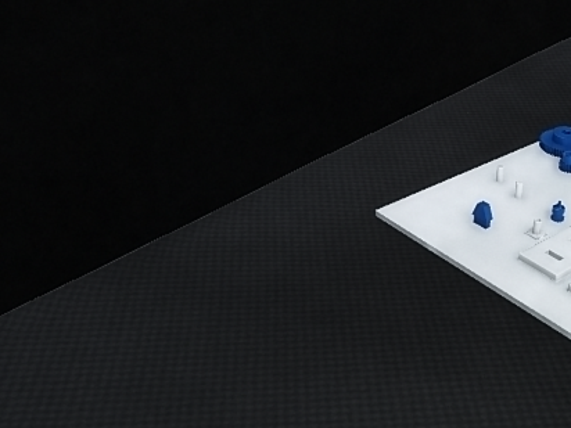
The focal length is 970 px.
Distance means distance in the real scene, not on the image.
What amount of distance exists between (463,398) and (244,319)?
215mm

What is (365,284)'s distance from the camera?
931 mm

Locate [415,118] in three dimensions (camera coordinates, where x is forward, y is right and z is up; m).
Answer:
(1.233, 0.167, 0.123)

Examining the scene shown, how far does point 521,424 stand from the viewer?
760 millimetres

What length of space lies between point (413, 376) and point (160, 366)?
21.3 centimetres

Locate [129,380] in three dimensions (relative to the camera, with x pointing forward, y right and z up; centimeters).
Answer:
(82.8, -12.5, -13.5)

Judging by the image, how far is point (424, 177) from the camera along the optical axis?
3.626ft

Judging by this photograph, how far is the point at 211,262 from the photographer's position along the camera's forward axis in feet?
3.177

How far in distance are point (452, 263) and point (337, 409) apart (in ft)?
0.766

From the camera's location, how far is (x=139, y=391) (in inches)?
32.12

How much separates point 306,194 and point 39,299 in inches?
11.98

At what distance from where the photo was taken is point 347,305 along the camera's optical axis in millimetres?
903

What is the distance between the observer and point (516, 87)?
4.296 ft

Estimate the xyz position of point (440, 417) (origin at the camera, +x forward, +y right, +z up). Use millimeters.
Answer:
(772, 124, -162)

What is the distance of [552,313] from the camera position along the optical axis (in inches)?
34.23

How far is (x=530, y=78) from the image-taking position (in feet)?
4.389
